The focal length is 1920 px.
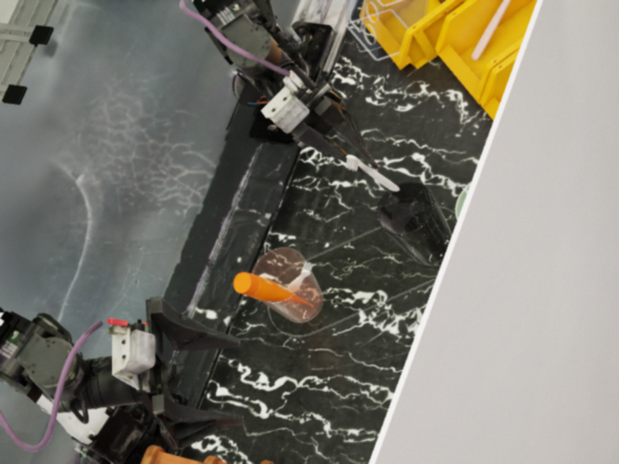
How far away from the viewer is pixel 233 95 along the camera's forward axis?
289.3cm

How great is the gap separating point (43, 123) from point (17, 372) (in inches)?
35.78

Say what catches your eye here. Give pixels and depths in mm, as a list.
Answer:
- clear pinkish cup (309, 288): 2592 mm
- pink toothbrush (486, 39): 2731 mm
- white toothbrush (390, 185): 2499 mm
- dark clear cup (408, 219): 2600 mm

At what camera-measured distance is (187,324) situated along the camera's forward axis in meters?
2.181

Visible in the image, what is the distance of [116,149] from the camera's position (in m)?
2.932

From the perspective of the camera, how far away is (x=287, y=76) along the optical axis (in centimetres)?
230.0

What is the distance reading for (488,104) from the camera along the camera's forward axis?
2668mm

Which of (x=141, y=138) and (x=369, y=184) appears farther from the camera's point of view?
(x=141, y=138)

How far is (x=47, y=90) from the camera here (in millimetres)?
3043

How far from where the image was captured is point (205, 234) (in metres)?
2.792

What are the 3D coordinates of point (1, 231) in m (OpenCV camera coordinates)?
(-0.472, -0.001, 2.945)

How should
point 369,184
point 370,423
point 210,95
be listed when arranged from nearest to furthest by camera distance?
point 370,423
point 369,184
point 210,95

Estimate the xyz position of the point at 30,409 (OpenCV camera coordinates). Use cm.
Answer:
(-40.2, 25.6, 277.0)

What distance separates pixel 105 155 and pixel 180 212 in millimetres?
184

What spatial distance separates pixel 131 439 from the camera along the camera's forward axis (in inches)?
99.76

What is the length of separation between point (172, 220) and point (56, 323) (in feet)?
2.209

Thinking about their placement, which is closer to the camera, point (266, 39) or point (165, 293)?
point (266, 39)

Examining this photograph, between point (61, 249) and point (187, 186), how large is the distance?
0.215 m
